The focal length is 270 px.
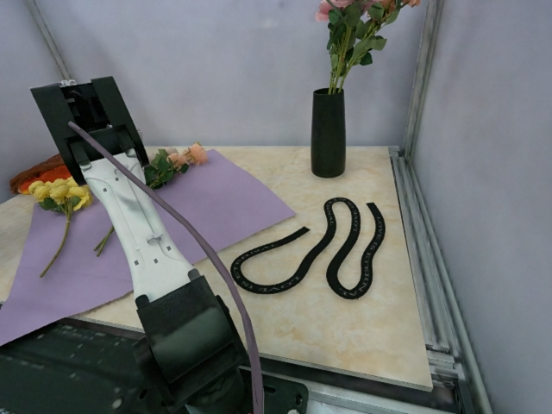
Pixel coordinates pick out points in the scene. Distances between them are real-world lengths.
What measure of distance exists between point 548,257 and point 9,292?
799 mm

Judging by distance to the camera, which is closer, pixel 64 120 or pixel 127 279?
pixel 64 120

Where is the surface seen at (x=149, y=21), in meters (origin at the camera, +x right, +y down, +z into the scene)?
(-0.393, -0.578, 0.850)

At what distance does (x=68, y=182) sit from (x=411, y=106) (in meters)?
0.995

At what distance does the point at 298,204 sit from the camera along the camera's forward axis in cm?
64.7

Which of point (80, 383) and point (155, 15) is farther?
point (155, 15)

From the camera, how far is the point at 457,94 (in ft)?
1.670

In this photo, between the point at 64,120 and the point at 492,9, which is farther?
the point at 492,9

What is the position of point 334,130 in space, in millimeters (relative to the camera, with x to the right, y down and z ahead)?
(141, -185, 662)

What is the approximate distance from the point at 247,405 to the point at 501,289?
1.073 feet

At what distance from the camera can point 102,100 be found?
1.144ft

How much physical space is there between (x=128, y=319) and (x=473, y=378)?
49.6 cm

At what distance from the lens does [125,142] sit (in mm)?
349

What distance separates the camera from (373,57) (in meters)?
0.759

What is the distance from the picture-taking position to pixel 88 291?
1.574 feet

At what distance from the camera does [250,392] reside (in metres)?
0.314

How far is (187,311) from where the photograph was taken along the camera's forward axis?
0.253 meters
